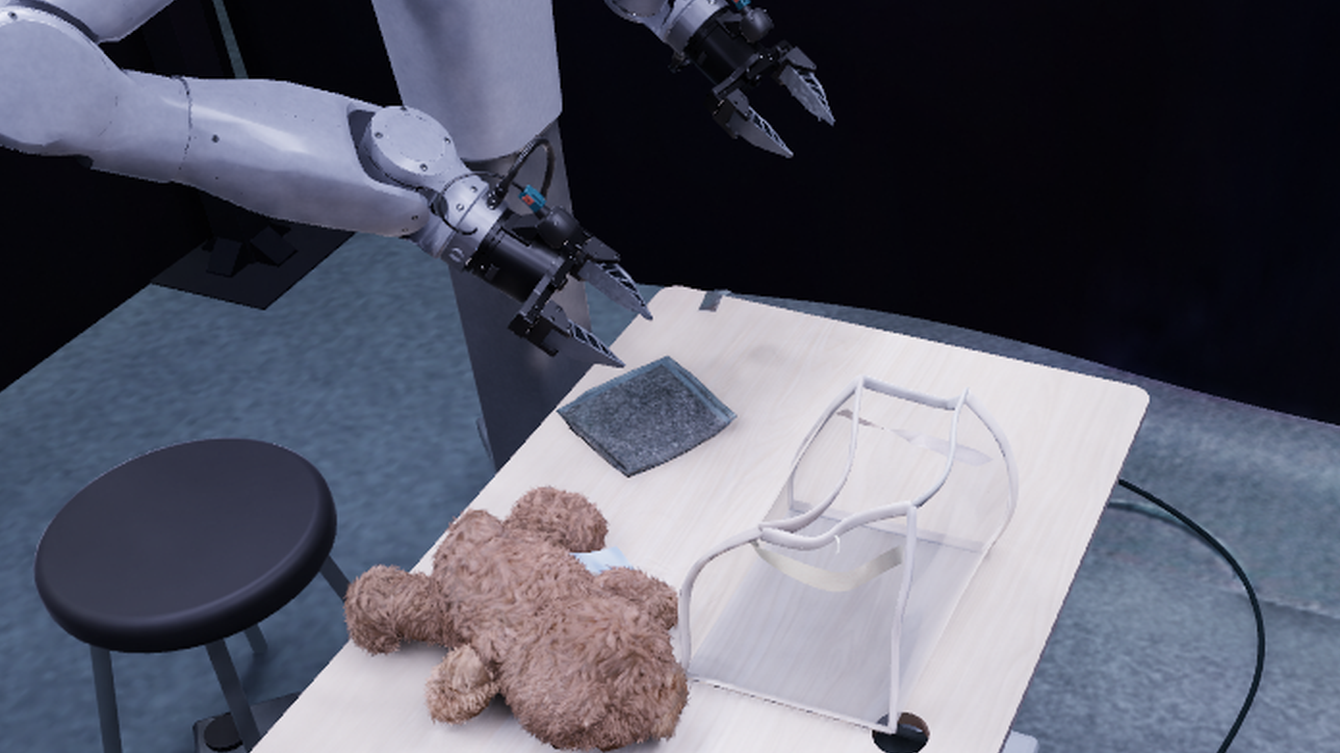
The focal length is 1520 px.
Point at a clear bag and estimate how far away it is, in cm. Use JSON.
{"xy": [855, 574], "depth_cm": 126.1}
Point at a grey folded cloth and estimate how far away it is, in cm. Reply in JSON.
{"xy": [634, 440], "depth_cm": 160.0}
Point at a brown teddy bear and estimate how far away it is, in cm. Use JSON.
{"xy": [568, 686], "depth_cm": 121.1}
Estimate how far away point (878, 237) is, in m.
2.744
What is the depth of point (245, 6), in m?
2.900
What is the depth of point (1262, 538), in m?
2.353
